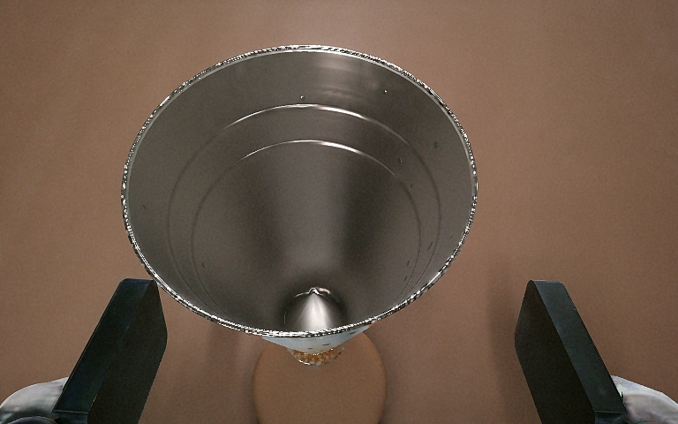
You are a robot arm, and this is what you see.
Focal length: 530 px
Query: Can you confirm point (520, 85) lies to the right of the end effector? Format: JSON
Result: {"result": true}
Query: So is point (18, 168) left of the fingers, or right of them? Format: JSON
Result: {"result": "left"}
Query: How much left-right adjustment before the fingers are lined up with point (60, 344), in m? Format: JSON Positive means right.
Result: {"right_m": -0.095}
Query: How much more must the gripper move forward for its fingers to be level with point (18, 168), in m? Format: JSON
Result: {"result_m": 0.083}
Query: distance camera point (60, 344)
(Unit: m) Format: JSON
Result: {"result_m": 0.177}
Query: Would point (520, 85) remain out ahead of the end effector after it moves 0.2 m forward? Format: JSON
Result: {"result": false}
